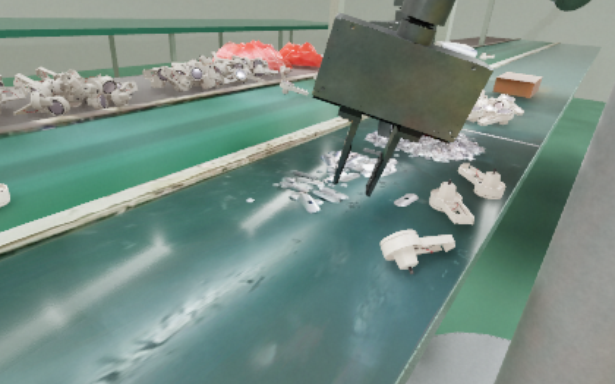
The estimated distance from the brown cardboard box at 511,85 to pixel 87,125 is 54.5 inches.
Relative to the camera, the white housing at 482,185 sits at a depth of 24.1 inches.
As for the brown cardboard box at 511,85 and pixel 337,62, the farther away is the brown cardboard box at 511,85.
Between pixel 87,125 and pixel 457,59, the more distant from the lens is pixel 87,125.
